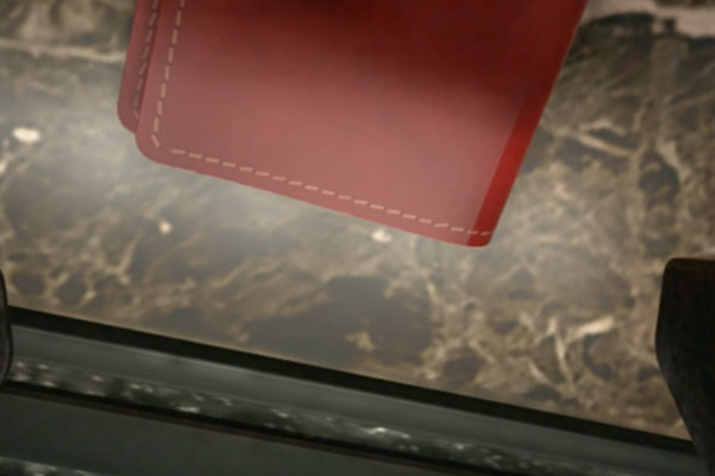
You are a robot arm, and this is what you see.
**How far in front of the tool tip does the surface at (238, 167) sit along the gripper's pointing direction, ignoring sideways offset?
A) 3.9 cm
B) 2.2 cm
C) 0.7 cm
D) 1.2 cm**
A

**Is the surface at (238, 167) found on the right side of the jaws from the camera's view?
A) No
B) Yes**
A

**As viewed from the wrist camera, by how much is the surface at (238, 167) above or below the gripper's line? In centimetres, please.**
Up 1.0 cm

